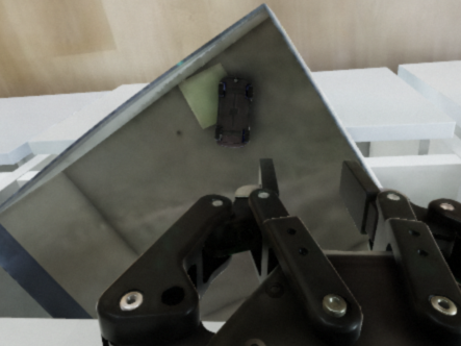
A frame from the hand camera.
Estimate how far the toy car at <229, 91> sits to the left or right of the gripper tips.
Left by 0.052 metres
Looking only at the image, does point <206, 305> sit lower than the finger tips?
Yes
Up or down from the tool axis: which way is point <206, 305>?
Down
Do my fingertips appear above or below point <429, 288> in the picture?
Above
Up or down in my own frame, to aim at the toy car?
Up
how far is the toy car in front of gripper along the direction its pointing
0.136 metres
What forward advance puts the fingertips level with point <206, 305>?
0.158 metres
